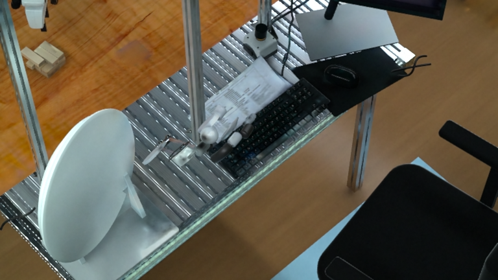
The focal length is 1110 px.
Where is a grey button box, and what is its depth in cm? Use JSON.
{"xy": [256, 46], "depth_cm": 322.0}
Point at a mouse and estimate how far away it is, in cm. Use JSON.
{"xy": [350, 77], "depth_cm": 318.1}
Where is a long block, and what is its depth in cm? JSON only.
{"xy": [37, 59], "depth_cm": 320.8}
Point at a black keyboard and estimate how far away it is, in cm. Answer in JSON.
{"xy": [289, 119], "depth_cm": 311.6}
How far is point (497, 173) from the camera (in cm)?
314.3
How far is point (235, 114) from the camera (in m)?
3.15
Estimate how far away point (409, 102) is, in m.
4.09
